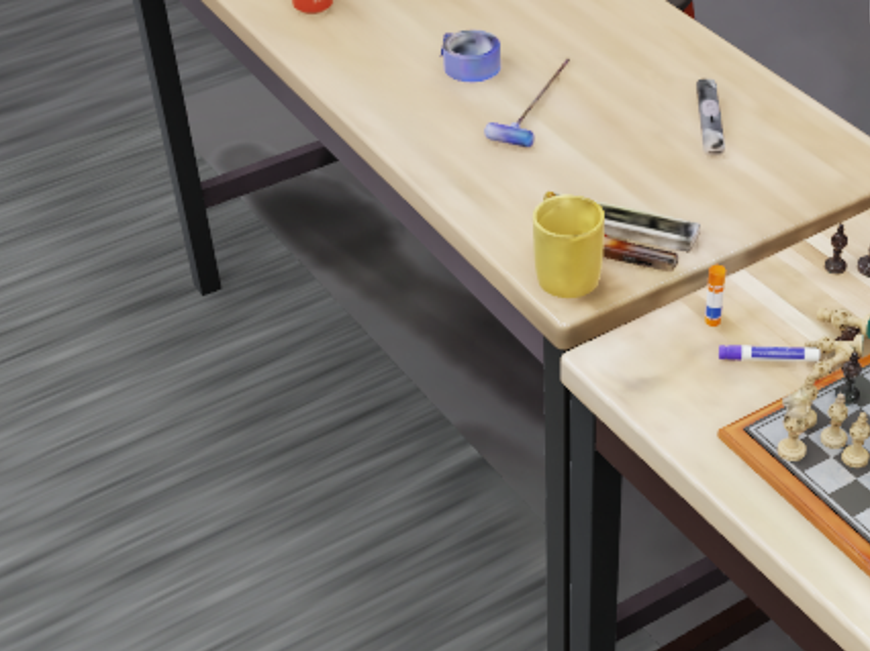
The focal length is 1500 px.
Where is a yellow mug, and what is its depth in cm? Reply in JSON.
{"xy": [556, 245], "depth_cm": 180.9}
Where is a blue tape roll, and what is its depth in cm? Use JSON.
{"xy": [476, 58], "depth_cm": 221.3}
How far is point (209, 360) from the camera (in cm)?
321.1
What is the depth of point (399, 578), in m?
2.761
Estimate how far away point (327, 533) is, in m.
2.844
